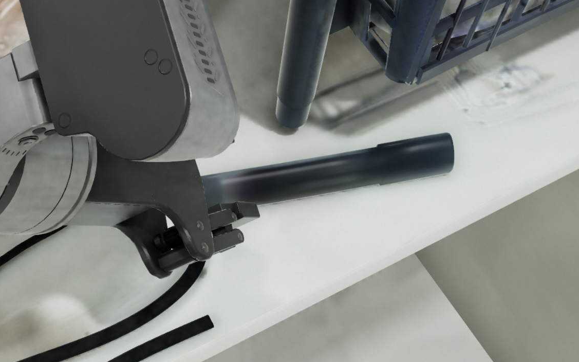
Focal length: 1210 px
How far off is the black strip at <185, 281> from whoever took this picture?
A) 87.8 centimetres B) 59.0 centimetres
B
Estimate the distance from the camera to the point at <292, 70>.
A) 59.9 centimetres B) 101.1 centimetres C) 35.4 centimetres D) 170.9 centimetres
A
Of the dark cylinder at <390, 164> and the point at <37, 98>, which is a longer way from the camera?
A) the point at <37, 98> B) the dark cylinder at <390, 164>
B
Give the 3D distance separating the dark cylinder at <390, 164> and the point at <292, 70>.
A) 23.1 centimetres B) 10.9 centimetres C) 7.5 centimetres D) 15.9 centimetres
C
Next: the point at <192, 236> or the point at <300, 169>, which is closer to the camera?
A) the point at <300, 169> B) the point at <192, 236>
B
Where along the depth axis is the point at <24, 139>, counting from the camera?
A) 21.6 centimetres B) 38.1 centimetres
B
